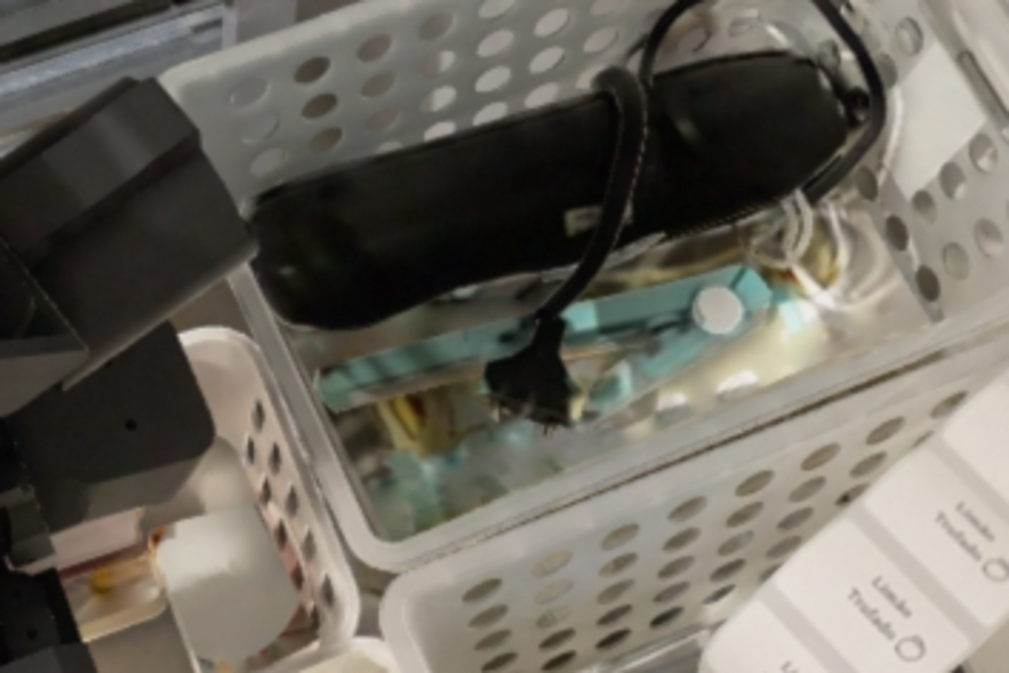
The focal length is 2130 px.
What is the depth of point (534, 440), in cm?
76.9
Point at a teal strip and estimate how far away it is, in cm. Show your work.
Location: (682, 326)
Endpoints: (633, 290), (681, 372)
Size in pixels = √((681 - 633)² + (372 - 290)²) = 95 px
True size ≈ 3.4 cm
Distance = focal length × true size / size in pixels = 2130 × 3.4 / 95 = 76.2 cm
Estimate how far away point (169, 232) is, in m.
0.52
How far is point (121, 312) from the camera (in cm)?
51.6
